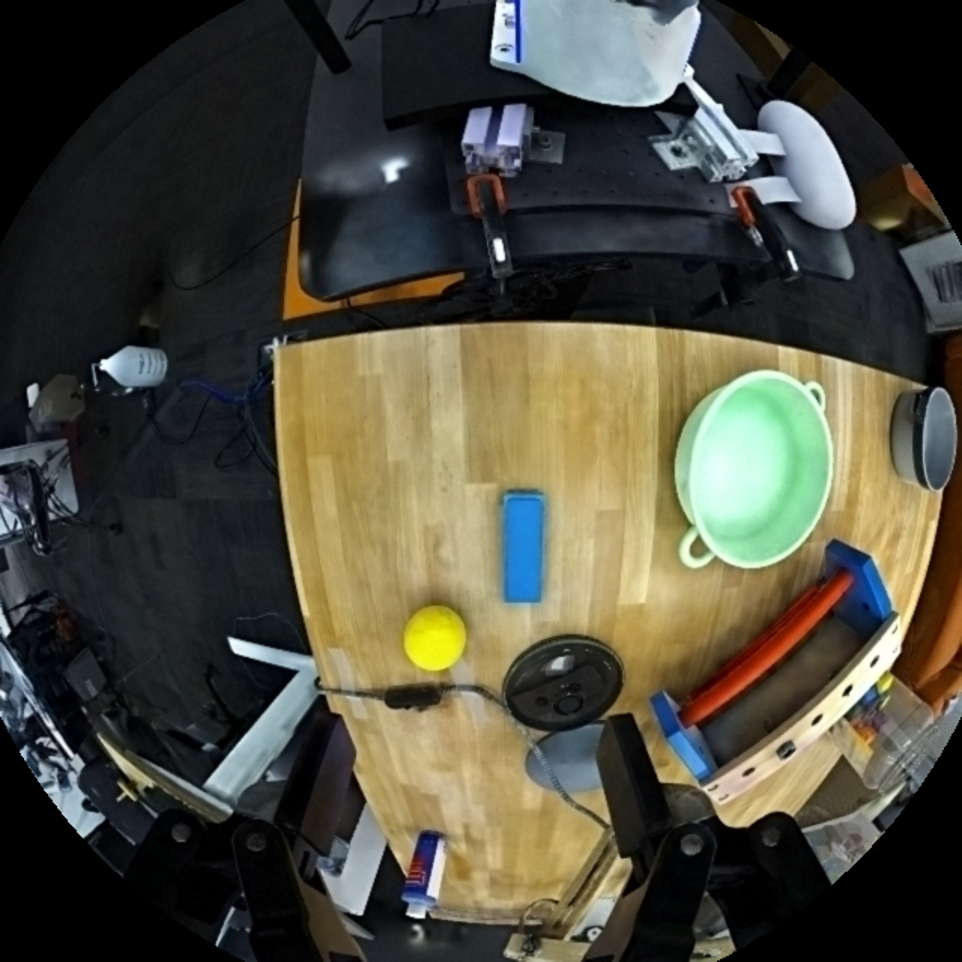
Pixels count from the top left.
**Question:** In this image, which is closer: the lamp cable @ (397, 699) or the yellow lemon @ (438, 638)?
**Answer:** the yellow lemon

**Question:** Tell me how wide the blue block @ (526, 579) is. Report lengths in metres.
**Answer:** 0.030m

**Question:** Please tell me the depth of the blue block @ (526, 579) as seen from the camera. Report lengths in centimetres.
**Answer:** 29.7cm

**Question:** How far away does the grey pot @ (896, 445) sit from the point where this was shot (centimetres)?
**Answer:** 23.1cm

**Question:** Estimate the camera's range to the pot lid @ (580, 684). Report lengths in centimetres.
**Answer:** 29.7cm

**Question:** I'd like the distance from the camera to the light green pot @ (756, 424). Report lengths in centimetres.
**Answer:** 26.5cm

